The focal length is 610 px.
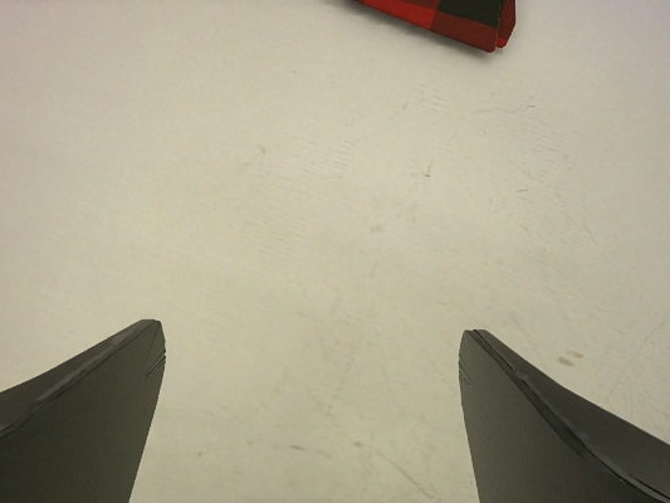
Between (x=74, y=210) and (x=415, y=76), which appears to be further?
(x=415, y=76)

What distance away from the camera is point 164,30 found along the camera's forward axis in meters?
0.34

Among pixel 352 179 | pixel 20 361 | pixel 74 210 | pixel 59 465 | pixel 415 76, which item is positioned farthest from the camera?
pixel 415 76

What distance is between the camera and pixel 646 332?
0.34m

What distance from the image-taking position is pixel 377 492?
29.4 cm

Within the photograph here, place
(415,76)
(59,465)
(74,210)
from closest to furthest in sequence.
1. (59,465)
2. (74,210)
3. (415,76)

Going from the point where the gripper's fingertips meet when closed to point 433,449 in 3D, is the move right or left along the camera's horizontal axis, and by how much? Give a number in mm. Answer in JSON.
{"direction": "right", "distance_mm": 54}

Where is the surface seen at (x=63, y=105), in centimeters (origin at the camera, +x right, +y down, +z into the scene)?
(-14.2, -7.7, 32.3)

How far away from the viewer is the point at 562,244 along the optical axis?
0.34 meters

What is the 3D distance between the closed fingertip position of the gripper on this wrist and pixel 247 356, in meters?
0.17

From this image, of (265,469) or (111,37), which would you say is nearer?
(265,469)

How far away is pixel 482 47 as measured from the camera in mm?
355

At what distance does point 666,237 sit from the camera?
1.160 ft

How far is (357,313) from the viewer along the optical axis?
31.6 centimetres

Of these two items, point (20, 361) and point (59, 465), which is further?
point (20, 361)

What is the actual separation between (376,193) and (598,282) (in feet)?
0.44

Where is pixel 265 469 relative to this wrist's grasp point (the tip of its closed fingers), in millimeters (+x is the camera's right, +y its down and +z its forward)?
(-27, 88, 154)

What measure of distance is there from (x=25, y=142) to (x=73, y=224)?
0.05m

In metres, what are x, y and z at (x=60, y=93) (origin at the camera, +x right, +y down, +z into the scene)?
(-0.144, -0.083, 0.324)

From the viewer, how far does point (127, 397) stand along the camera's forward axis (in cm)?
12.1

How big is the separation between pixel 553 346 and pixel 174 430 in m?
0.20

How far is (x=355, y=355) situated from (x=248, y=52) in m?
0.18

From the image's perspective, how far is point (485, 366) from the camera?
12.2cm

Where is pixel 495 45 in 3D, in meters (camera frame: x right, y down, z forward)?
(0.094, -0.120, 0.356)

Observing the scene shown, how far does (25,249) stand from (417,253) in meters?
0.20

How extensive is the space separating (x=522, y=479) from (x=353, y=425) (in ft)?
0.68

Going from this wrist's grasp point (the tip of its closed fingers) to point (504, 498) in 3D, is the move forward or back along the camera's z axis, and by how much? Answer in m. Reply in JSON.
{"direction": "back", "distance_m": 0.025}
